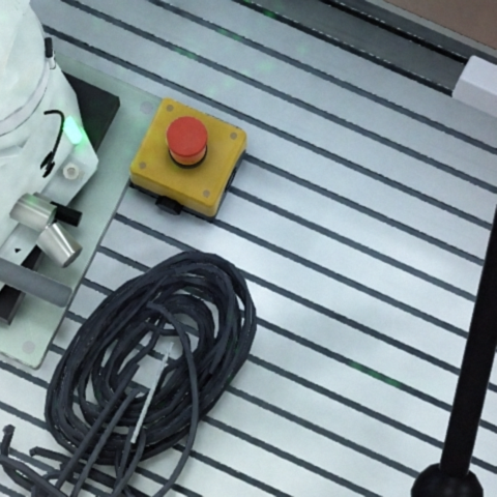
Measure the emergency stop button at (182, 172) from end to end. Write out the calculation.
True size ≈ 8.7 cm
Endpoints: (164, 211), (209, 115)
Apparent size = √((209 − 164)² + (211 − 115)²) = 106 px
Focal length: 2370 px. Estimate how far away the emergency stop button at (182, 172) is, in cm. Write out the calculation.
Depth = focal length × true size ÷ apparent size = 2370 × 8.7 ÷ 106 = 194.5 cm
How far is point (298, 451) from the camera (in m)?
1.886
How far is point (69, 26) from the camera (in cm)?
197.0
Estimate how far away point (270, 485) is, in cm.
188.1
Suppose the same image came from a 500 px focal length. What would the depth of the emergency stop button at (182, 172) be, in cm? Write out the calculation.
Depth = focal length × true size ÷ apparent size = 500 × 8.7 ÷ 106 = 41.0 cm
